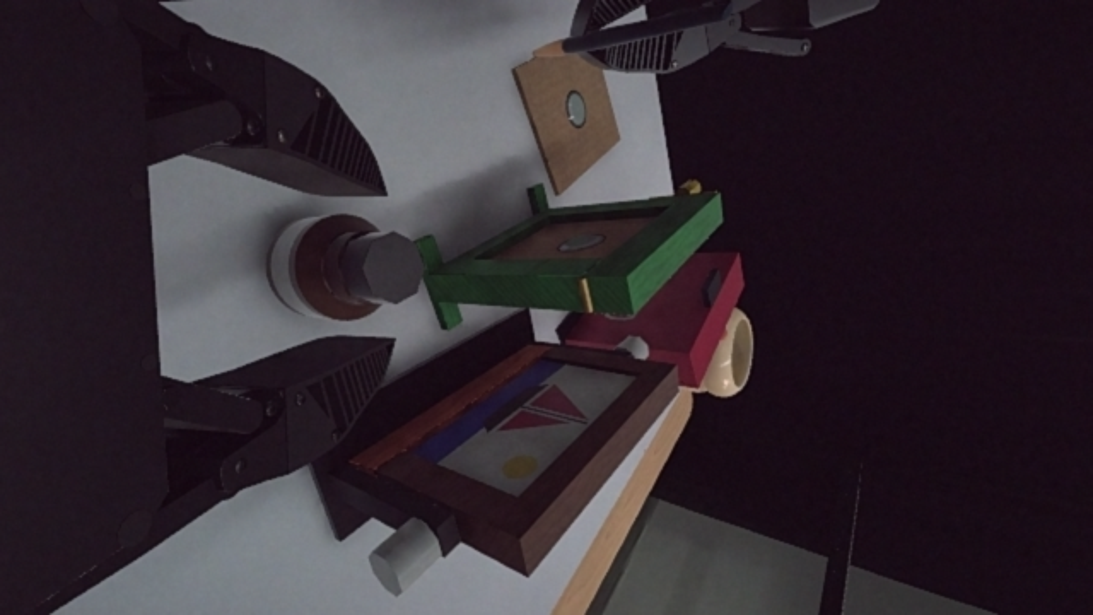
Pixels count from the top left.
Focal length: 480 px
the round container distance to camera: 21.3 centimeters
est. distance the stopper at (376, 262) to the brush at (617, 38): 14.6 centimeters
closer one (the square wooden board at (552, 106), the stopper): The stopper
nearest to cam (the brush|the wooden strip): The brush
